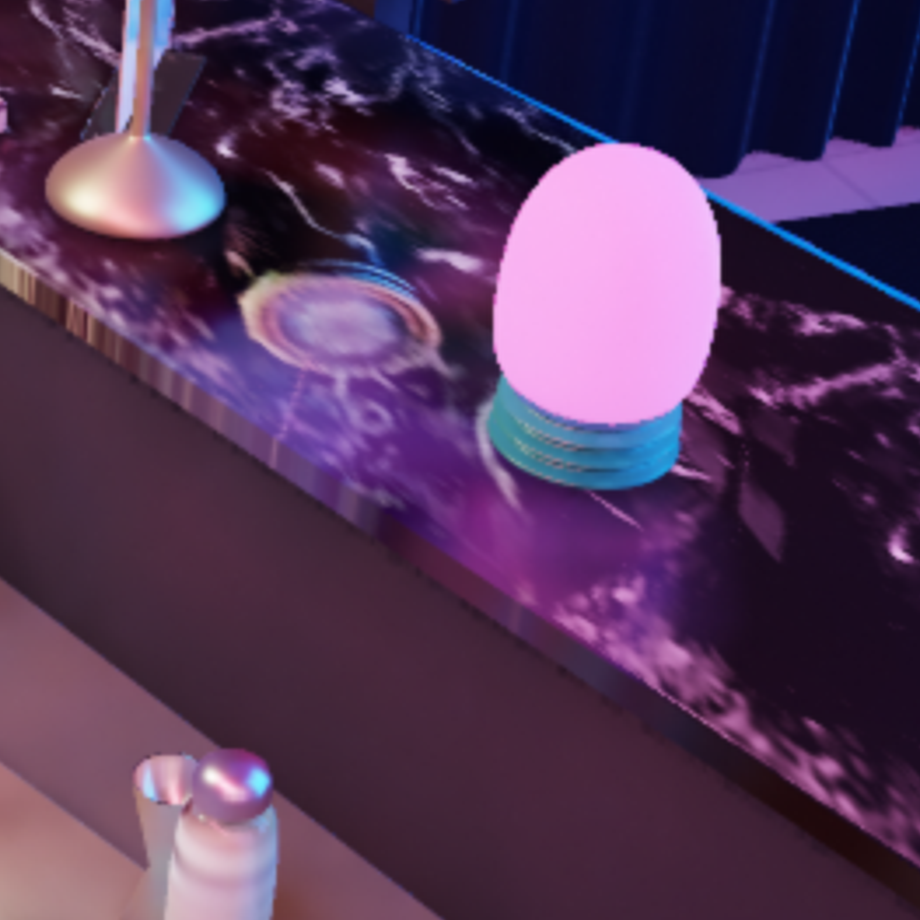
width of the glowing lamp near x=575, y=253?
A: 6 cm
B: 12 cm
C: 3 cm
B: 12 cm
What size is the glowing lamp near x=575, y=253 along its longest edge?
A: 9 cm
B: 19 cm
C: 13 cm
B: 19 cm
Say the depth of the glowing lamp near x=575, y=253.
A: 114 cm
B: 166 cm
B: 166 cm
